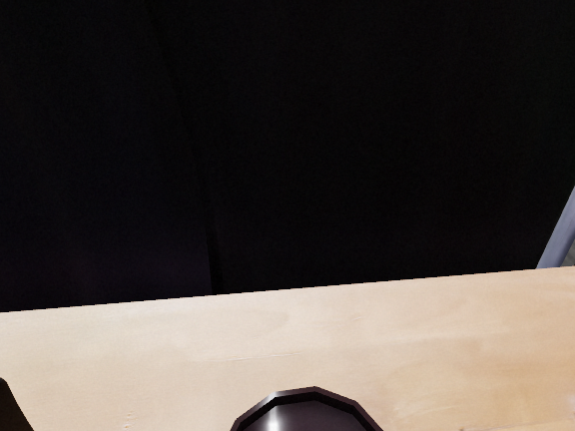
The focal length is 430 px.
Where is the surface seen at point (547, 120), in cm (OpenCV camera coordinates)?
(36.8, -13.5, 59.8)

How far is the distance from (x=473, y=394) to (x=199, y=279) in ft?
1.527

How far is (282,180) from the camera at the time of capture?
65.8 centimetres

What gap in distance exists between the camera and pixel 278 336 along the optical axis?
36.6cm

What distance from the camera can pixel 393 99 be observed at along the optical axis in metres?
0.571

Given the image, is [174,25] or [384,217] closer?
[174,25]

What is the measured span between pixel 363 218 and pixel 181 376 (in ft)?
1.390

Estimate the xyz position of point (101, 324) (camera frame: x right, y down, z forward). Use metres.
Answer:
(-0.159, 0.094, 0.381)

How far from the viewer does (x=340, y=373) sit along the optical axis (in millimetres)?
336

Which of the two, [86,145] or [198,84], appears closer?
[86,145]

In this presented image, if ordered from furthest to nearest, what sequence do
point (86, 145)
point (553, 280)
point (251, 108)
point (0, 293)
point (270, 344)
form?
point (0, 293) > point (251, 108) > point (86, 145) > point (553, 280) > point (270, 344)

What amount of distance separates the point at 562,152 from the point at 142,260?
0.648 m

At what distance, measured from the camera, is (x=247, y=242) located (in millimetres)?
741

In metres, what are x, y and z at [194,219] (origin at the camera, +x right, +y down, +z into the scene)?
(-0.132, 0.006, 0.625)

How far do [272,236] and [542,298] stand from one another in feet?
1.398

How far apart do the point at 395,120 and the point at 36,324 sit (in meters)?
0.473

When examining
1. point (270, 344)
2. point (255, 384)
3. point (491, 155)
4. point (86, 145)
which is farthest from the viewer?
point (491, 155)

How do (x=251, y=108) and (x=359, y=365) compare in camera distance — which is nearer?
(x=359, y=365)

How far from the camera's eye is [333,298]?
1.309 feet

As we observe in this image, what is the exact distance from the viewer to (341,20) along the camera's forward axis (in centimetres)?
52.0

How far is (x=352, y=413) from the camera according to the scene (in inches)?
6.10

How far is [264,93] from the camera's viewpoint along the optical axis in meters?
0.577

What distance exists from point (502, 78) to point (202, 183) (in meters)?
0.463
